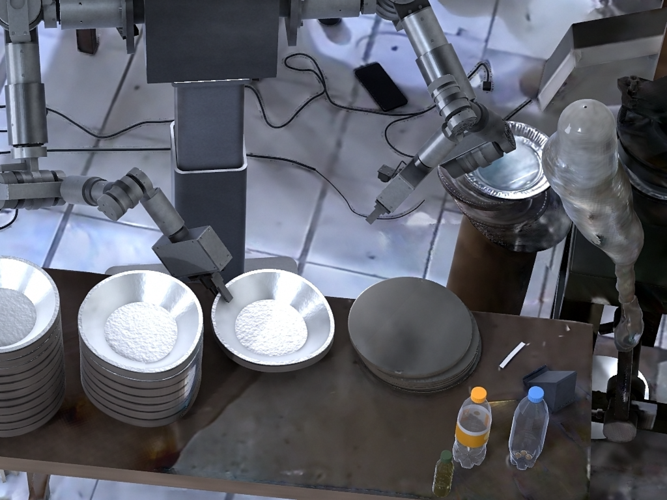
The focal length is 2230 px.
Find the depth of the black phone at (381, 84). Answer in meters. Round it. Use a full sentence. The z-distance from the camera to the black phone at (381, 84) is 6.1 metres.
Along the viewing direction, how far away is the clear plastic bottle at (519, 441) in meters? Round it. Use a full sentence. The clear plastic bottle at (519, 441) appears at a camera distance of 4.3 metres.
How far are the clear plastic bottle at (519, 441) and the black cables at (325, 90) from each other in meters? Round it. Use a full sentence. The black cables at (325, 90) lie at a distance from the clear plastic bottle at (519, 441) of about 2.0 metres.
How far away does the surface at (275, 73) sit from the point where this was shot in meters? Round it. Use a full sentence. The range from the camera to the surface at (275, 73) is 4.7 metres.
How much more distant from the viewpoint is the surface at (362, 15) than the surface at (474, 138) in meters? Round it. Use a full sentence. From the camera, the surface at (362, 15) is more distant than the surface at (474, 138) by 1.8 metres.
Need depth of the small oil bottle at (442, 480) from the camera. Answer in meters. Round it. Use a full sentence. The range from the camera to the small oil bottle at (442, 480) is 4.2 metres.
